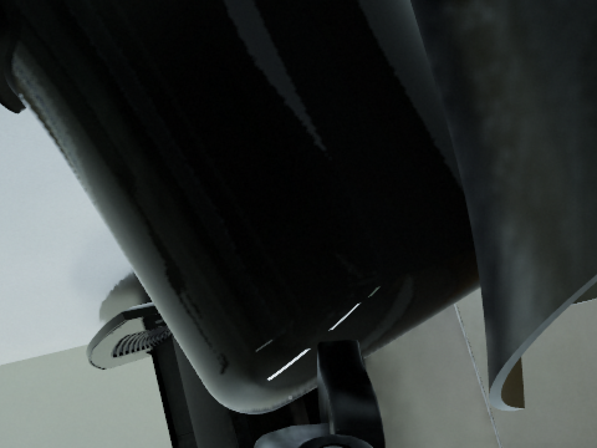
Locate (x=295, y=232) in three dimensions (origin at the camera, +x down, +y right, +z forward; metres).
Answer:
(0.002, -0.001, 0.266)

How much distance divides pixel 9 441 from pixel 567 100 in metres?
1.505

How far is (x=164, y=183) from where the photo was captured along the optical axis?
279 millimetres

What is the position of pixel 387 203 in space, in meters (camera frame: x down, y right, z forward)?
(-0.006, 0.025, 0.266)

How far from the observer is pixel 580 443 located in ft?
1.685

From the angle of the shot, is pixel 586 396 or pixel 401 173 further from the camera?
pixel 586 396

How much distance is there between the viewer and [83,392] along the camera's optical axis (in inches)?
61.30

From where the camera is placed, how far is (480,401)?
512mm

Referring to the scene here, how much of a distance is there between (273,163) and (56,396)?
4.489ft

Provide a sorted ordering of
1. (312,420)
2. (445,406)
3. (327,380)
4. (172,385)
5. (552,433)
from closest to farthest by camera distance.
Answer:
1. (327,380)
2. (552,433)
3. (445,406)
4. (312,420)
5. (172,385)

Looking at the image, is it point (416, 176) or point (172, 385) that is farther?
point (172, 385)

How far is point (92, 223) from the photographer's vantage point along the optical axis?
0.623 m

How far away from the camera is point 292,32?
27.2 cm

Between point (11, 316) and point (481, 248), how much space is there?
742mm

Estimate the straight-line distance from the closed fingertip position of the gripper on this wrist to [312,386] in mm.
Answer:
122

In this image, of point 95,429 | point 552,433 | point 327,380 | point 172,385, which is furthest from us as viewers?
point 95,429

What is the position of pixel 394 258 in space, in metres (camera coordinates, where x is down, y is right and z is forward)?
(0.010, 0.027, 0.263)

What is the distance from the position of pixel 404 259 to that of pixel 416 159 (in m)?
0.030

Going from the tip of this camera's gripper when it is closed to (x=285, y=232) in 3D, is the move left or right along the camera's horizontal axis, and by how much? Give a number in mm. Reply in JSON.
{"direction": "left", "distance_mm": 35}

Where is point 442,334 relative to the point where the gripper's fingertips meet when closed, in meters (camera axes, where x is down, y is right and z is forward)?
(0.034, 0.051, 0.372)

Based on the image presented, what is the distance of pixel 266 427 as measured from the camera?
78.4cm

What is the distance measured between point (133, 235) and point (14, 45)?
7.3 cm

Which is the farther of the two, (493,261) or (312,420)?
(312,420)

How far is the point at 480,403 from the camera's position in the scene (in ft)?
1.682

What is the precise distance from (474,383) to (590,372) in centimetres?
6.9

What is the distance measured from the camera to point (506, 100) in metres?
0.149

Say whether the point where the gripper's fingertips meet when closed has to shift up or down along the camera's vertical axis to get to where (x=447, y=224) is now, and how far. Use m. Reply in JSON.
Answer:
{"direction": "up", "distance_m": 0.029}
